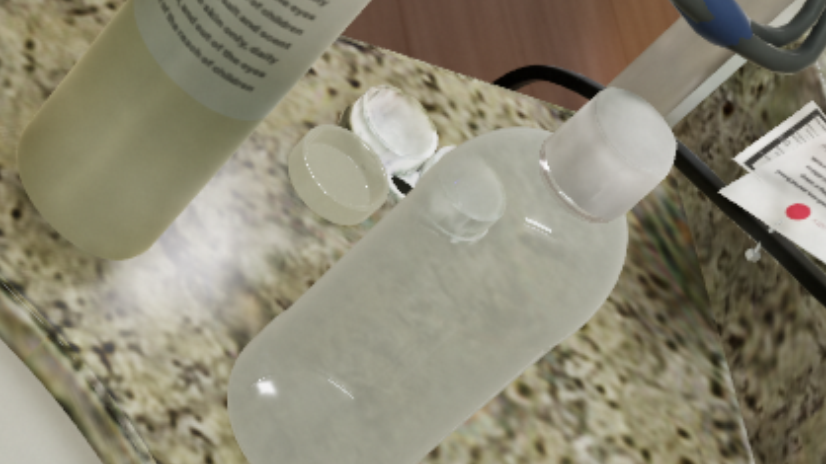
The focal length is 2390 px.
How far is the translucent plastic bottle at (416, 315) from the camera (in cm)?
65.5
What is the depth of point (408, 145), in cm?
81.5
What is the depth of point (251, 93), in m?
0.629
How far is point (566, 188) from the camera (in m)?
0.618
